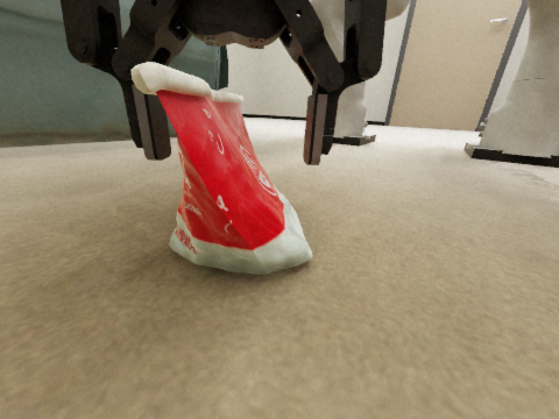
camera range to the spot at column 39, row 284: 0.100 m
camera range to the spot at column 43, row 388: 0.063 m
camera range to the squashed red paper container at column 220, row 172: 0.079 m
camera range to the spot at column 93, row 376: 0.067 m
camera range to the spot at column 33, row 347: 0.074 m
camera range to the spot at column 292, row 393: 0.065 m
